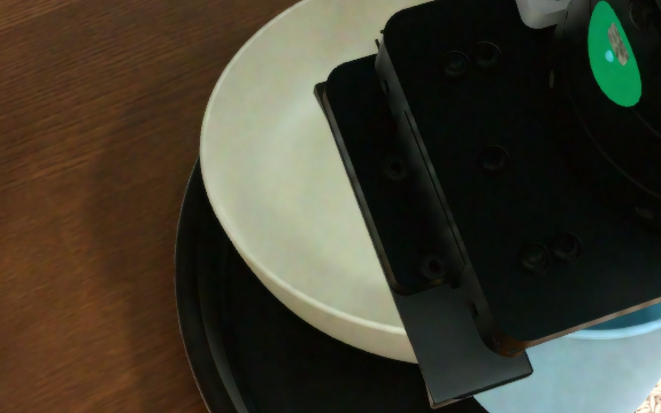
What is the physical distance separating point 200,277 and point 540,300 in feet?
1.093

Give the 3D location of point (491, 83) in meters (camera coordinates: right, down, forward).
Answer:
(0.029, -0.022, 0.257)

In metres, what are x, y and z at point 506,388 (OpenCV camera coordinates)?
(0.044, 0.045, 0.357)

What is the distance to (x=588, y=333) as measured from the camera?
31.0 cm

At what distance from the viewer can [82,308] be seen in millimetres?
583

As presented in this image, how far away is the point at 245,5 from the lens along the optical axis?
70.0cm

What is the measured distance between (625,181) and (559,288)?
2.2 cm

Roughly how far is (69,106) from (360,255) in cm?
16.6

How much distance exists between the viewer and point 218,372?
53.4cm

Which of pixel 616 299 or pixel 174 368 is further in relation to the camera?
pixel 174 368

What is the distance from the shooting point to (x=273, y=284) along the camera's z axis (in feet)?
1.723

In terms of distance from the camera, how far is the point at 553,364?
32.8 centimetres

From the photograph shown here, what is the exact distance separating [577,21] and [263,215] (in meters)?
0.365

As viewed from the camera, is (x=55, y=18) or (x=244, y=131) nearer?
(x=244, y=131)

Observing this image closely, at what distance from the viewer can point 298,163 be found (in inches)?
24.26

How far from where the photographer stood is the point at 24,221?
616mm

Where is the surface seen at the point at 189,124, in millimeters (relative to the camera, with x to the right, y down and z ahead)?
(-64, -37, 648)

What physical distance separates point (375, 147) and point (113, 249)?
0.346 metres

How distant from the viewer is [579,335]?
310 millimetres

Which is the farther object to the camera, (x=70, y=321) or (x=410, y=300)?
(x=70, y=321)

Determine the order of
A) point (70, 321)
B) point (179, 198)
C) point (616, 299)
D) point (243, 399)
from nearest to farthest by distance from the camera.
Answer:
point (616, 299) → point (243, 399) → point (70, 321) → point (179, 198)

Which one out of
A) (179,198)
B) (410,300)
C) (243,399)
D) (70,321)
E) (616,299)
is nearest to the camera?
(616,299)

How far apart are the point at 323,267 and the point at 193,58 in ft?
0.489
